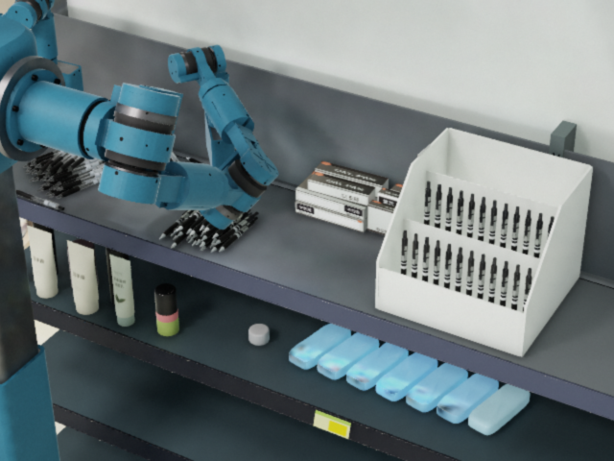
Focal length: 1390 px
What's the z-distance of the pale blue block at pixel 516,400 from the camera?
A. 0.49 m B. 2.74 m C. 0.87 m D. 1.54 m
B
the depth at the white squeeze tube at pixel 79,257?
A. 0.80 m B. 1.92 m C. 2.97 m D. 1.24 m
C
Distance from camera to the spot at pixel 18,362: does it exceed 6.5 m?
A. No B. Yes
A
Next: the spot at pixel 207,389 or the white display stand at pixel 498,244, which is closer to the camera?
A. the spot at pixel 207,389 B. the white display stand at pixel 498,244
B
